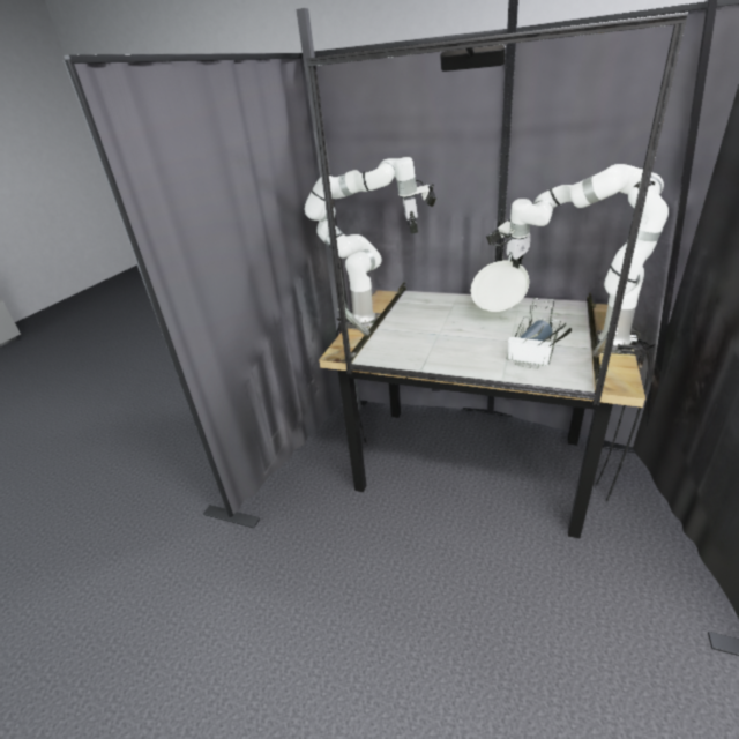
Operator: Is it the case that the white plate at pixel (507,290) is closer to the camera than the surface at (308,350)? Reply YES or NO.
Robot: YES
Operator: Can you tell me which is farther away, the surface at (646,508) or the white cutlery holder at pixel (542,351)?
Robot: surface at (646,508)
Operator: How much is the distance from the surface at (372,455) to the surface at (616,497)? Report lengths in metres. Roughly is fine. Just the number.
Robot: 1.2
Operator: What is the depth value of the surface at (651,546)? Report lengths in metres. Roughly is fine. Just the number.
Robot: 2.0
